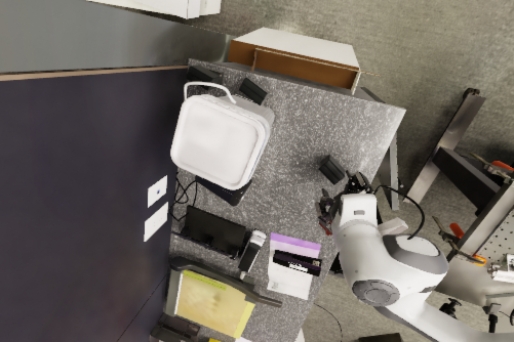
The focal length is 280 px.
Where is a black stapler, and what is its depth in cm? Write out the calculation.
Position in the image: (287, 258)
Edge pixels: (272, 256), (320, 268)
Span in the image = √((320 - 272)² + (268 - 256)²) = 49 px
True span ≈ 16.5 cm
Distance from the camera = focal length · true span / span in the image = 280 · 16.5 / 49 = 94.3 cm
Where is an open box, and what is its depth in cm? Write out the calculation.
Position in the image: (317, 67)
Edge pixels: (231, 42), (380, 75)
Span in the image = √((380 - 231)² + (75 - 42)²) = 153 px
True span ≈ 53.0 cm
Distance from the camera = focal length · true span / span in the image = 280 · 53.0 / 153 = 97.0 cm
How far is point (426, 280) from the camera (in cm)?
46.7
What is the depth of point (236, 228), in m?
1.00
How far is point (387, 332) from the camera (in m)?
2.08
